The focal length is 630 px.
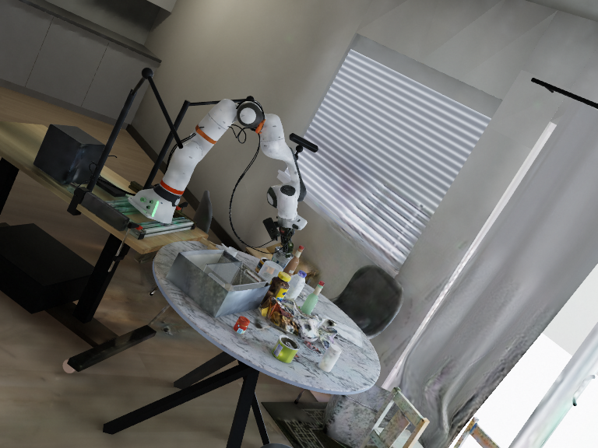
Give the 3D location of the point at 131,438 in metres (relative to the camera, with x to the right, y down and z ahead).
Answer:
(-0.703, 0.902, 2.655)

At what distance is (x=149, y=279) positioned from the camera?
4.087 metres

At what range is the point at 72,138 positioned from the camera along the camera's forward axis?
276.3 cm

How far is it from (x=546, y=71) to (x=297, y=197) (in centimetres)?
171.6

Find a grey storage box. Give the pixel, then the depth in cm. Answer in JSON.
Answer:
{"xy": [200, 292], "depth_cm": 232.6}

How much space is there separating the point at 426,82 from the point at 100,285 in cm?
248.0

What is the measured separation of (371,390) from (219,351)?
91.4 centimetres

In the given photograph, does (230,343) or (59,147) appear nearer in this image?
(230,343)

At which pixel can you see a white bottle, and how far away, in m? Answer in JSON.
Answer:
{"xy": [324, 363], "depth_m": 2.349}

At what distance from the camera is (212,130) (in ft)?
9.022

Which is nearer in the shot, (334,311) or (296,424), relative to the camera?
(334,311)

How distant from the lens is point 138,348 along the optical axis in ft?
10.817

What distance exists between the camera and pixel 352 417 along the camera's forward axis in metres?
3.387

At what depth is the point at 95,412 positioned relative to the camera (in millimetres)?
2686

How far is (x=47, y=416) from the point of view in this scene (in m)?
2.523

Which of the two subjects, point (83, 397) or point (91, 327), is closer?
point (83, 397)

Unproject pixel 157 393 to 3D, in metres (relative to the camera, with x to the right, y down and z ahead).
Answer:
(-0.677, 0.815, 3.023)

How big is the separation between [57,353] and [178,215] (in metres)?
0.852

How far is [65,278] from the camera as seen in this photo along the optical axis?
304.8 centimetres
